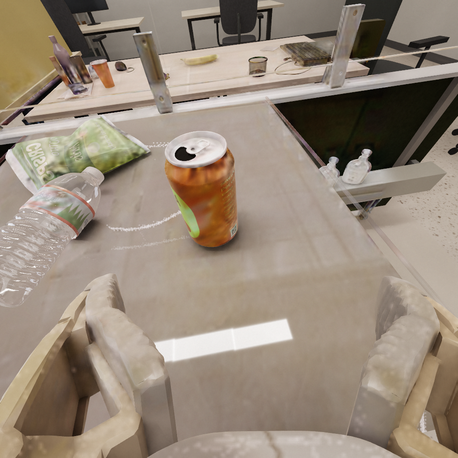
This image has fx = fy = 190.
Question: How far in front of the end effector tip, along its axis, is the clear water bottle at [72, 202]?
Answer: Approximately 0.136 m.

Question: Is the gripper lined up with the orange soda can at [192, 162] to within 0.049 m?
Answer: No.

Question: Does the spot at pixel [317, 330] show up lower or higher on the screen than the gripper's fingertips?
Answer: The spot at pixel [317, 330] is lower in the camera image.

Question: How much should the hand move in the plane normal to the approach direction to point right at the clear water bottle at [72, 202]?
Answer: Shift 0.210 m left and 0.031 m up.

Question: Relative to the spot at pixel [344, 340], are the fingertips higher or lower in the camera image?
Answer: The fingertips are higher in the camera image.

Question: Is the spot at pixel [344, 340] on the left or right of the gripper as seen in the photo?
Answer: Easy: right.

